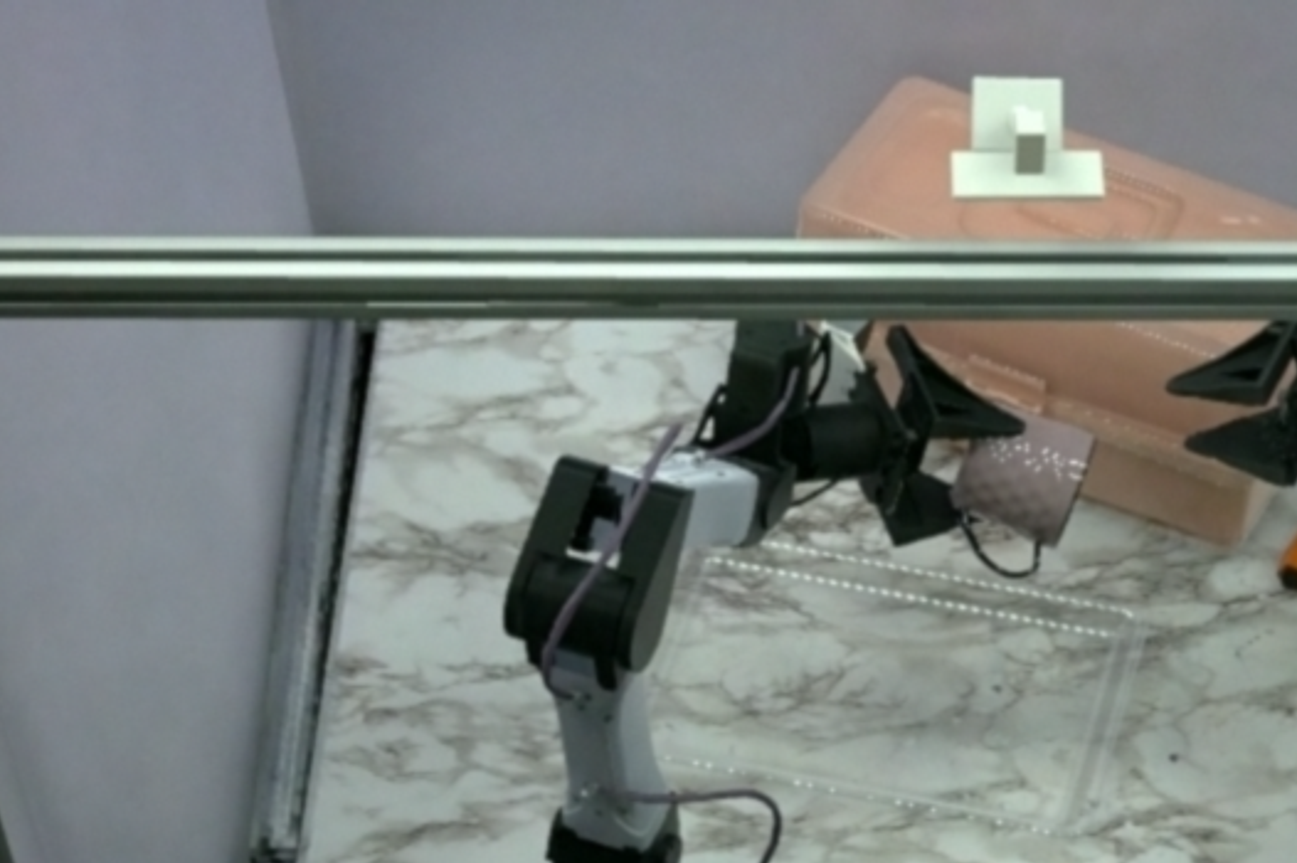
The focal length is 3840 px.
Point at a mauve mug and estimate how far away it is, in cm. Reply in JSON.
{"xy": [1051, 464], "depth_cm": 281.1}
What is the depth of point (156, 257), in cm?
189.6
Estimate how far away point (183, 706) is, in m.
2.694
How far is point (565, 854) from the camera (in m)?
2.689
